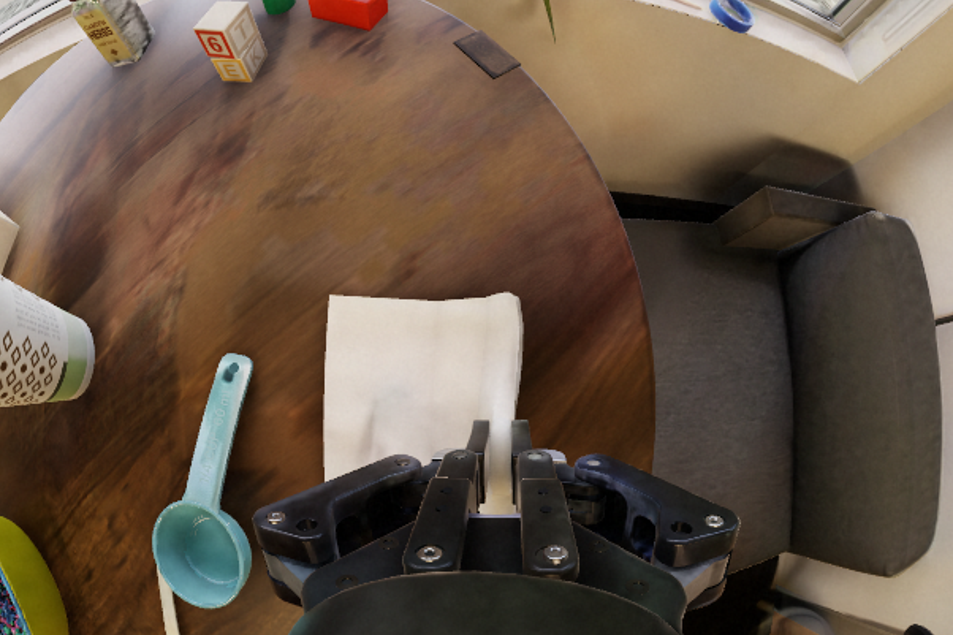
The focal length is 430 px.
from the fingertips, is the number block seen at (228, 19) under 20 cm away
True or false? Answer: False.
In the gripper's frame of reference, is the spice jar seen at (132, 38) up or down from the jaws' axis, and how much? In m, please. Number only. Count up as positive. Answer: 0.287
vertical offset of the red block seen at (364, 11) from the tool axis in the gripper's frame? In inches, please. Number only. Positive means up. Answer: 10.6
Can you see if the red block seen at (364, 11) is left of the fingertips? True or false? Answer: True.
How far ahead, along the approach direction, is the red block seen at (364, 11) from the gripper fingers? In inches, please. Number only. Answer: 4.1
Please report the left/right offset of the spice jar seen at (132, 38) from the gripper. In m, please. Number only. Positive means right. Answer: -0.327
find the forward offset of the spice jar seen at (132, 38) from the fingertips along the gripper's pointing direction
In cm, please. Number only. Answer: 6.8
